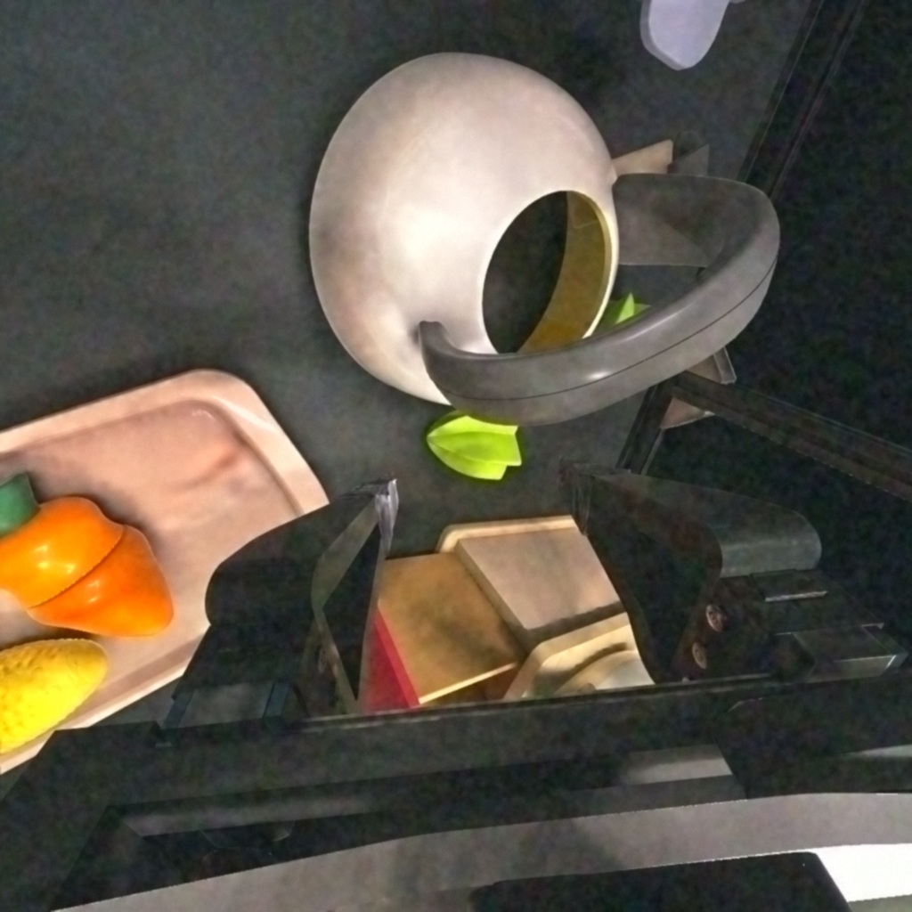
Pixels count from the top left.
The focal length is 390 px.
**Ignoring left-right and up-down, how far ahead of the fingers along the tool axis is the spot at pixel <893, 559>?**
Still 0.9 inches.

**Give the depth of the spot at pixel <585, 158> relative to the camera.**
4.6 inches.

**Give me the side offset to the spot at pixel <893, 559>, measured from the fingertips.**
Probably 9.9 inches to the right.

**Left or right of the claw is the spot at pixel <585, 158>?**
Hmm, right.

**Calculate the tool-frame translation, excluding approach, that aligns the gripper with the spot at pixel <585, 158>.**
Move 1.3 inches to the right and 3.9 inches up.

